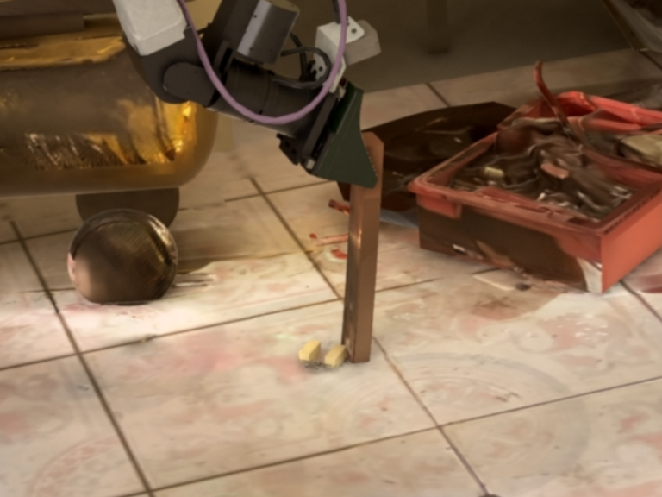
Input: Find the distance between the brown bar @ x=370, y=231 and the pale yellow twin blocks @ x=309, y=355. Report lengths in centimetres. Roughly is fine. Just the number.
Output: 16
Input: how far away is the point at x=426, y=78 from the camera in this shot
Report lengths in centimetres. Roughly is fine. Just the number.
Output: 335
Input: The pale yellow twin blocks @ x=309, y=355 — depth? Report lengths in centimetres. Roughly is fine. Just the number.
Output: 266
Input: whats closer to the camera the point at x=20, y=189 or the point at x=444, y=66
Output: point at x=20, y=189
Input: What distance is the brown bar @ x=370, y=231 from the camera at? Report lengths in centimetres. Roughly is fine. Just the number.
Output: 260
